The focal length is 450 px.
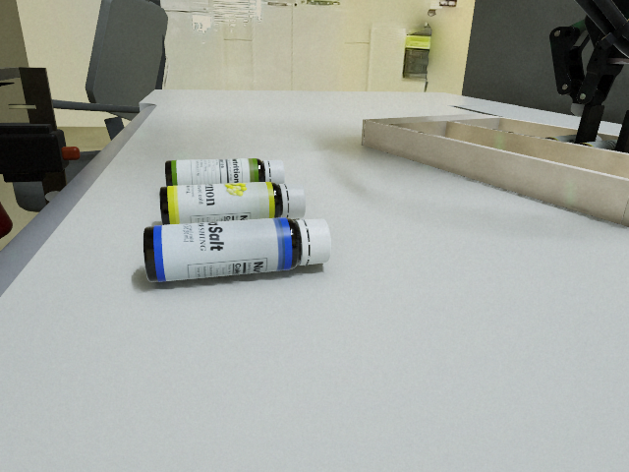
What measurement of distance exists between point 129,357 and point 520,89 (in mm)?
1096

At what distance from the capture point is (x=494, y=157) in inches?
13.62

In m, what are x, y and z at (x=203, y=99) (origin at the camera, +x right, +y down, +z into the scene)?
(-0.217, -0.267, 0.889)

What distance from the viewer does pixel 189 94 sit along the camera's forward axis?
97.5 centimetres

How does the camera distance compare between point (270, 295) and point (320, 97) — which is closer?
point (270, 295)

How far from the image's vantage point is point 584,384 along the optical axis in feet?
0.456

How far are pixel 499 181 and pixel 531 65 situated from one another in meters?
0.800

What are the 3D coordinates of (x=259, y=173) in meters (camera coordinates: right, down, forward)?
(-0.036, -0.042, 0.302)

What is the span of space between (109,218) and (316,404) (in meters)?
0.188

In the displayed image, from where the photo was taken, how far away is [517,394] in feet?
0.440

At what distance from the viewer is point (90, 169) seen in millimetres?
381

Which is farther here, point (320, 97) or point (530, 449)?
point (320, 97)

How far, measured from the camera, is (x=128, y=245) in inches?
8.94

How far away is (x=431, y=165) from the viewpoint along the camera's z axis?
1.329 ft

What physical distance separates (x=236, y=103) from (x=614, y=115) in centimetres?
67.6

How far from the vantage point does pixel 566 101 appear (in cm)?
90.2

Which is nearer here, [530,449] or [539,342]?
[530,449]

